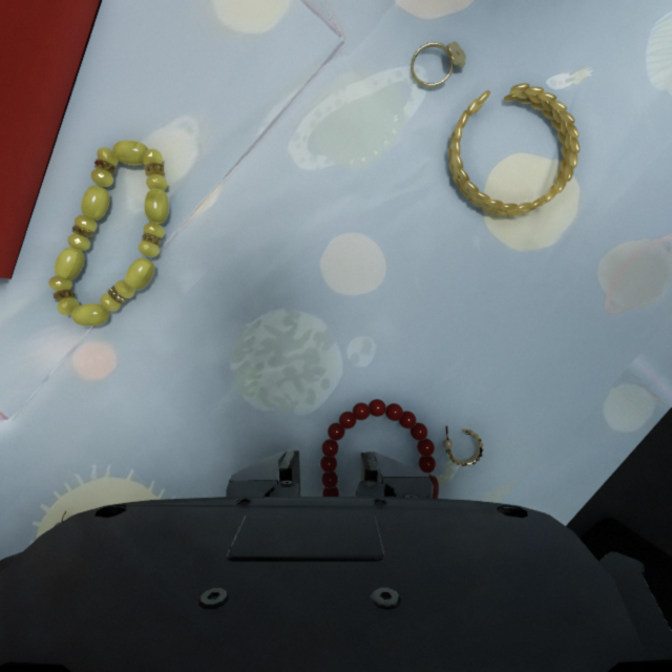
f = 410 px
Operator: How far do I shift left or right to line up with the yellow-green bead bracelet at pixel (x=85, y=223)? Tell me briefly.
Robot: 110 millimetres to the left, approximately.
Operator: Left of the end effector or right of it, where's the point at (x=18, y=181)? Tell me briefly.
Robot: left
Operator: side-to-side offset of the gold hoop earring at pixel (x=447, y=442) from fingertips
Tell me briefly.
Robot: Roughly 53 millimetres to the right.
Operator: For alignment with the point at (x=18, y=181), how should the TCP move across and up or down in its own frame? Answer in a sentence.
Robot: The alignment correction needed for the point at (x=18, y=181) in the gripper frame is 136 millimetres to the left and 128 millimetres up.
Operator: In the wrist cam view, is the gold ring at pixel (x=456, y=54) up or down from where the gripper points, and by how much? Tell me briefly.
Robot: Estimate: 188 millimetres up.
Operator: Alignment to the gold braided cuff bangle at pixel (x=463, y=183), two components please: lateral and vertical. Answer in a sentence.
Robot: Move 59 millimetres to the right and 129 millimetres up.
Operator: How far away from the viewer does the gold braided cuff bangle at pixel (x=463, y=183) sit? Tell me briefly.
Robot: Depth: 183 millimetres.
